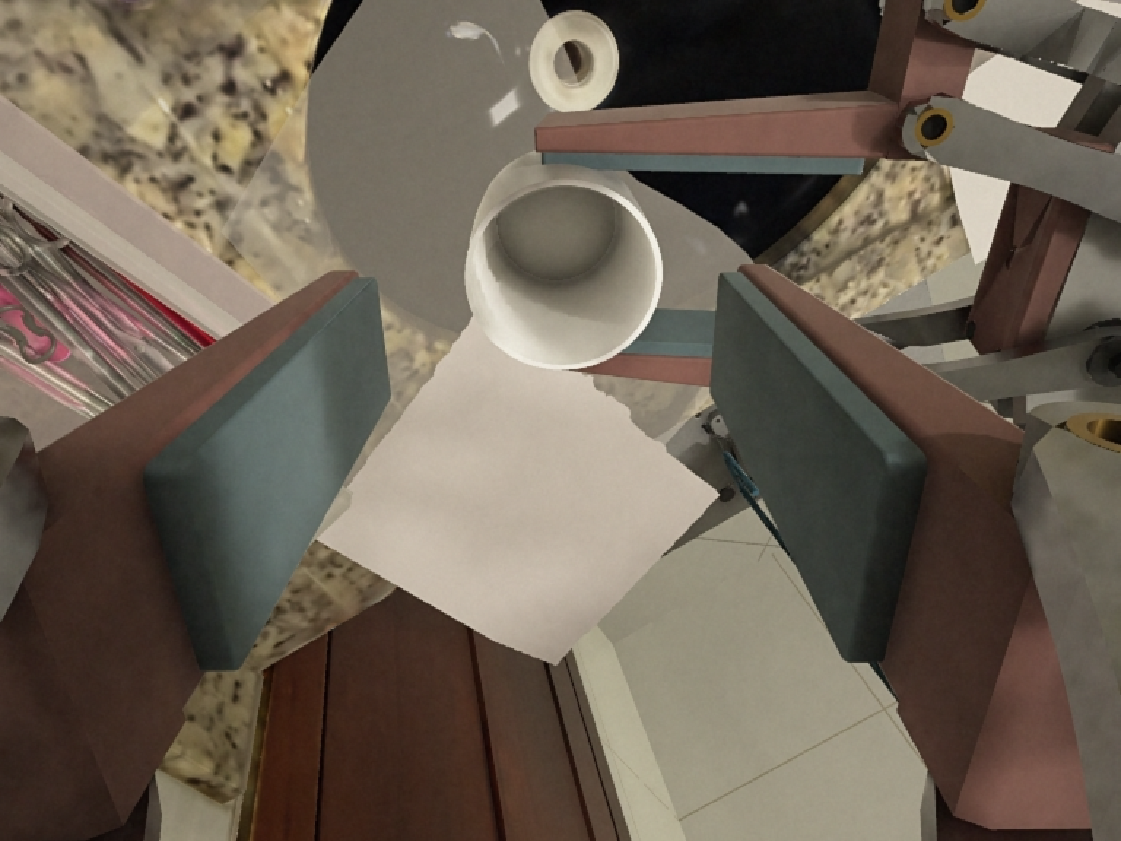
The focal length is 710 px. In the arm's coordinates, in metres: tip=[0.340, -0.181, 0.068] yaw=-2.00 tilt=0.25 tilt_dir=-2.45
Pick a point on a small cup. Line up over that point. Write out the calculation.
Small cup: at (597, 278)
Where the gripper would land: (489, 222)
Error right in the picture ≈ 0.025 m
Error up in the picture ≈ -0.014 m
Picture right, in the arm's axes = (cos(yaw), sin(yaw)) = (cos(-2.00), sin(-2.00)) = (-0.416, -0.909)
Picture up, in the arm's axes = (-sin(yaw), cos(yaw)) = (0.909, -0.416)
Move = error right · picture right + error up · picture up = 0.025 · (-0.416, -0.909) + (-0.014) · (0.909, -0.416) = (-0.023, -0.017) m
New position = tip + move = (0.340, -0.181) + (-0.023, -0.017) = (0.317, -0.198) m
Distance to move = √((-0.023)² + (-0.017)²) = 0.029 m
Lined up before the move (within 0.02 m)? 0.029 ≥ 0.02, so no
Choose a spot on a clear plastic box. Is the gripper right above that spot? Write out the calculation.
Clear plastic box: at (228, 305)
Where the gripper would land: (489, 222)
Error right in the picture ≈ -0.097 m
Error up in the picture ≈ -0.069 m
Picture right, in the arm's axes = (cos(yaw), sin(yaw)) = (cos(-2.00), sin(-2.00)) = (-0.416, -0.909)
Picture up, in the arm's axes = (-sin(yaw), cos(yaw)) = (0.909, -0.416)
Move = error right · picture right + error up · picture up = -0.097 · (-0.416, -0.909) + (-0.069) · (0.909, -0.416) = (-0.022, 0.117) m
New position = tip + move = (0.340, -0.181) + (-0.022, 0.117) = (0.318, -0.064) m
Distance to move = √((-0.022)² + 0.117²) = 0.119 m
Lined up (within 0.02 m)? 0.119 ≥ 0.02, so no
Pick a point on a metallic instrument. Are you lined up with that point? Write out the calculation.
Metallic instrument: at (45, 294)
Where the gripper would land: (489, 222)
Error right in the picture ≈ -0.182 m
Error up in the picture ≈ -0.070 m
Picture right, in the arm's axes = (cos(yaw), sin(yaw)) = (cos(-2.00), sin(-2.00)) = (-0.416, -0.909)
Picture up, in the arm's axes = (-sin(yaw), cos(yaw)) = (0.909, -0.416)
Move = error right · picture right + error up · picture up = -0.182 · (-0.416, -0.909) + (-0.070) · (0.909, -0.416) = (0.012, 0.195) m
New position = tip + move = (0.340, -0.181) + (0.012, 0.195) = (0.352, 0.014) m
Distance to move = √(0.012² + 0.195²) = 0.195 m
Lined up (within 0.02 m)? 0.195 ≥ 0.02, so no
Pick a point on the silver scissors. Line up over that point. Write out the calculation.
Silver scissors: at (153, 356)
Where the gripper would land: (489, 222)
Error right in the picture ≈ -0.146 m
Error up in the picture ≈ -0.105 m
Picture right, in the arm's axes = (cos(yaw), sin(yaw)) = (cos(-2.00), sin(-2.00)) = (-0.416, -0.909)
Picture up, in the arm's axes = (-sin(yaw), cos(yaw)) = (0.909, -0.416)
Move = error right · picture right + error up · picture up = -0.146 · (-0.416, -0.909) + (-0.105) · (0.909, -0.416) = (-0.035, 0.176) m
New position = tip + move = (0.340, -0.181) + (-0.035, 0.176) = (0.305, -0.005) m
Distance to move = √((-0.035)² + 0.176²) = 0.179 m
Lined up before the move (within 0.02 m)? 0.179 ≥ 0.02, so no
